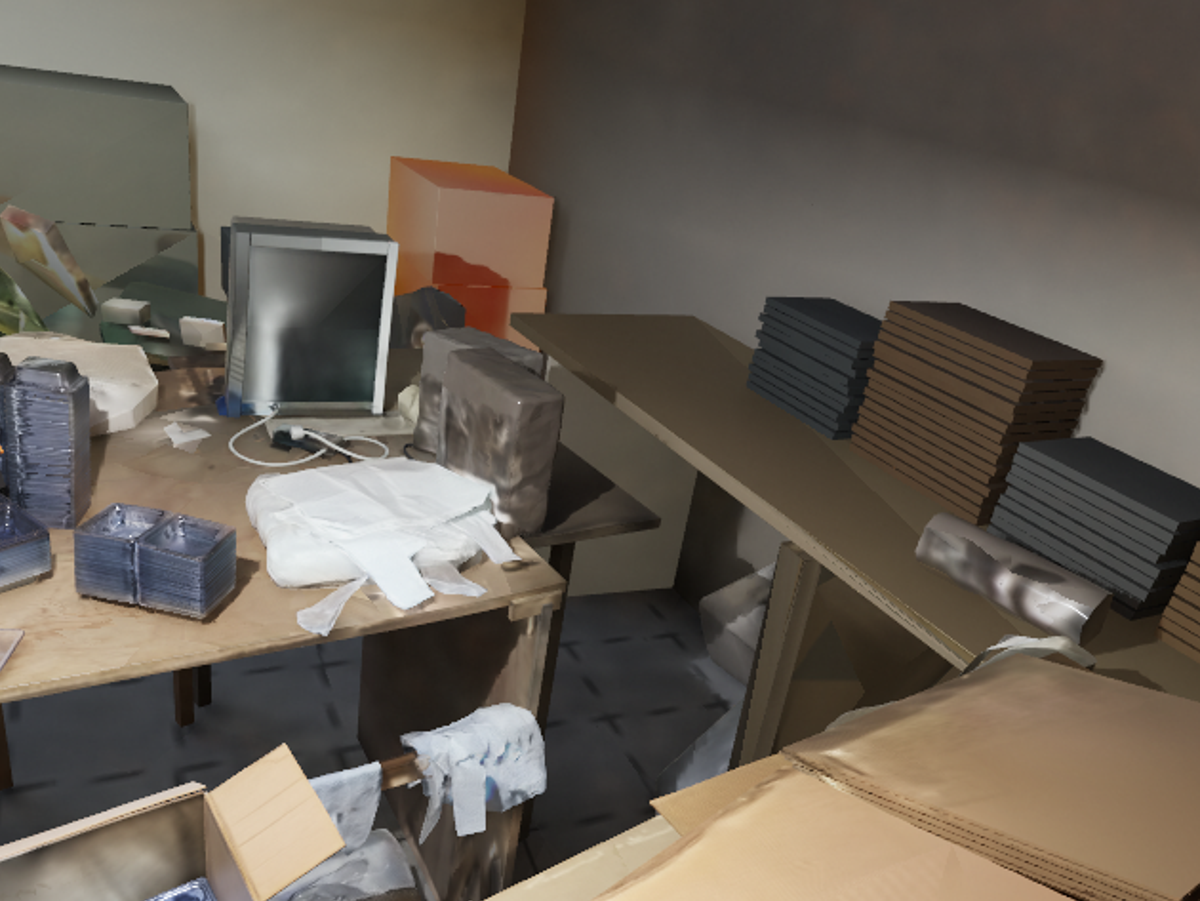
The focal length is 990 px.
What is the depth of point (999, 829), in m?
1.02
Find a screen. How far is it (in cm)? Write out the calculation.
Position in the image: (332, 351)
Edge pixels: (307, 414), (315, 223)
Apparent size = √((315 − 307)² + (414 − 223)²) = 191 px
True size ≈ 44.3 cm
Distance from the camera = focal length × true size / apparent size = 990 × 44.3 / 191 = 229.6 cm
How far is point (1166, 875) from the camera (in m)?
0.95
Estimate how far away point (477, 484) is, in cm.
195.8
